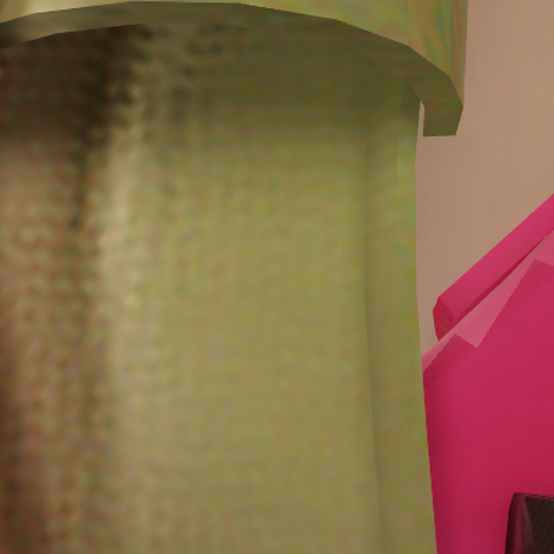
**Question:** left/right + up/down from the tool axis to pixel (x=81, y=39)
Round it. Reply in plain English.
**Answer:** In the wrist camera view, aligning the jaws with pixel (x=81, y=39) takes a move of 2 centimeters left and 8 centimeters up.

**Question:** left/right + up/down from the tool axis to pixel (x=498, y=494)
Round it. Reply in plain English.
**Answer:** In the wrist camera view, aligning the jaws with pixel (x=498, y=494) takes a move of 5 centimeters right and 1 centimeter up.

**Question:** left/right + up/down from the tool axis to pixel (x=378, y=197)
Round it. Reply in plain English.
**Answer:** In the wrist camera view, aligning the jaws with pixel (x=378, y=197) takes a move of 3 centimeters right and 5 centimeters up.

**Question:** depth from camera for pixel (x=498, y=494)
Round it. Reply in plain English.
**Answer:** From the viewpoint of this photo, pixel (x=498, y=494) is 14 centimeters away.

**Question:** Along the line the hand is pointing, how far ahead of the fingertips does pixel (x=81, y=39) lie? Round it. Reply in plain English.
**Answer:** Along the gripper's pointing direction, pixel (x=81, y=39) lies ahead of the fingertips by 2 centimeters.

